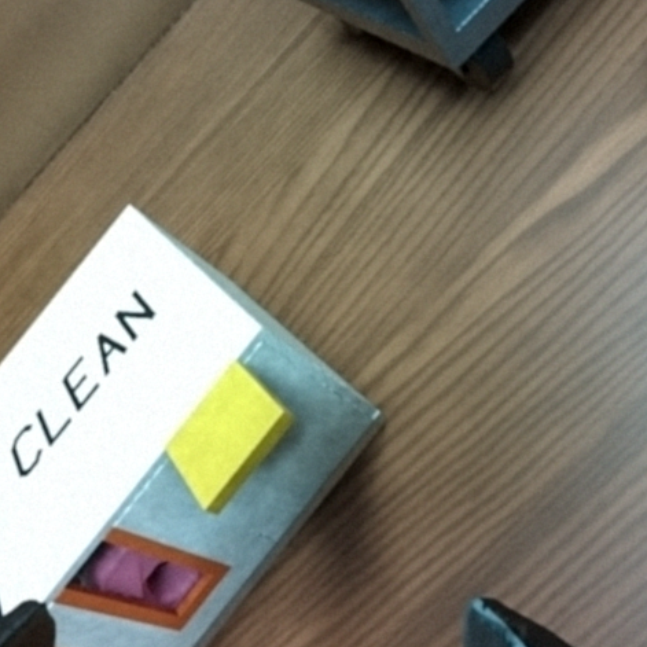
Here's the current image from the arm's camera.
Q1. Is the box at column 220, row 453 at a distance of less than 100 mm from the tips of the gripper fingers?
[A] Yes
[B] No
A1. [A]

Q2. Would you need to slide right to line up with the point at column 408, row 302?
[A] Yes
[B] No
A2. [A]

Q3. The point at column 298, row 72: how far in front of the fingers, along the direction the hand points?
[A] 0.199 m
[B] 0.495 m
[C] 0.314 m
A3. [C]

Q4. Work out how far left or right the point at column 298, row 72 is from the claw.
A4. 0.020 m right.

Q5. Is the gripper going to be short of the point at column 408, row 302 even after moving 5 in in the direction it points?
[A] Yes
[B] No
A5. [A]

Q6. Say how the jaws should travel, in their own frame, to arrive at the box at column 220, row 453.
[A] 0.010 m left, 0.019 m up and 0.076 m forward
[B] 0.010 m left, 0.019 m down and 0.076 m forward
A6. [B]

